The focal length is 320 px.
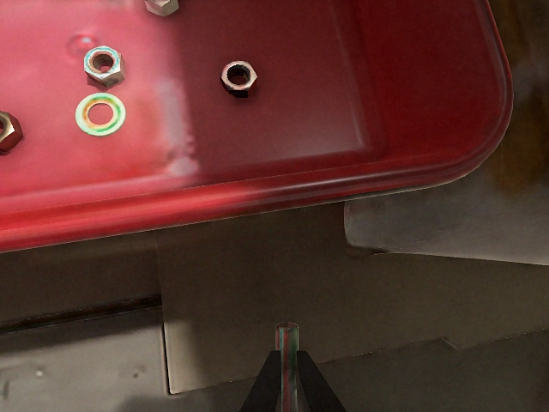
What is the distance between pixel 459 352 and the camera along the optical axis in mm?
209

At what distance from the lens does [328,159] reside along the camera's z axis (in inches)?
4.53

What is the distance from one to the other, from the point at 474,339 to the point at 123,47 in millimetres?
255

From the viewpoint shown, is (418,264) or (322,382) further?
(418,264)

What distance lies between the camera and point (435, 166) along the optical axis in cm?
7.3

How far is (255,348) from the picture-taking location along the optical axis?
0.631 feet

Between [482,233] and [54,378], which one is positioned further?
[54,378]

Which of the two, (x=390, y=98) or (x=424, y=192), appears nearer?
(x=390, y=98)

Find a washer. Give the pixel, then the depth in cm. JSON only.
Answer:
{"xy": [99, 99], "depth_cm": 11.0}

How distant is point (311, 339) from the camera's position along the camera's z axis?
7.76 inches

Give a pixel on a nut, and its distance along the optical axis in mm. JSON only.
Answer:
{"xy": [226, 82], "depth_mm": 111}

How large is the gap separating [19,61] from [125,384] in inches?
6.75

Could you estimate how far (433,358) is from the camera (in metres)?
0.21

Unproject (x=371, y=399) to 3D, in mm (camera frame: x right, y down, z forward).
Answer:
(60, 121, 197)

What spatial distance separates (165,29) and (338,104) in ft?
0.24

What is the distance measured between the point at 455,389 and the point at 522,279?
0.295ft

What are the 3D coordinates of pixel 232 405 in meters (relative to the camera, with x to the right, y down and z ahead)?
(-0.025, 0.119, 0.188)

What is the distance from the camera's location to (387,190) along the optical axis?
7.4 cm

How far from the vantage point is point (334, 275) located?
20.8 cm
